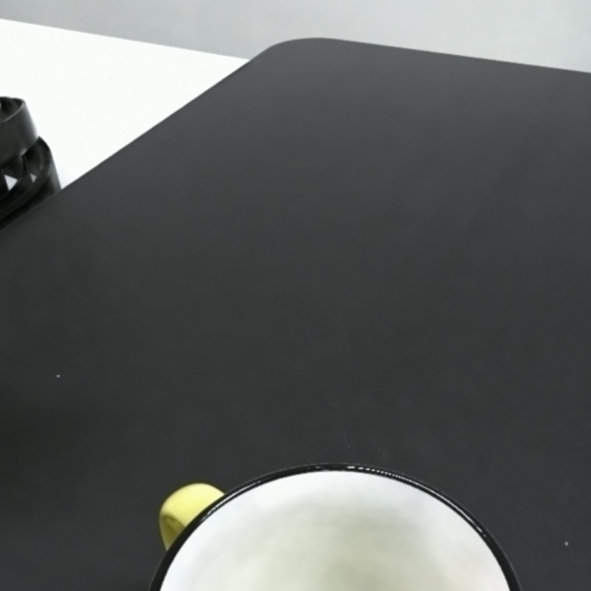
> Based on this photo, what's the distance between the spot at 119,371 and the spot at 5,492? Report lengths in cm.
8.7 cm
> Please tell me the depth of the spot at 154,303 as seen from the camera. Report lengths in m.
0.438 m
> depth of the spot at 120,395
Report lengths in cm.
37.5 cm
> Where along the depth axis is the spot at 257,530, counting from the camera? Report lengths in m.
0.218 m
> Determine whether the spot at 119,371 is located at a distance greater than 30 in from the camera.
no
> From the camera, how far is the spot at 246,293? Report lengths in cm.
44.4 cm
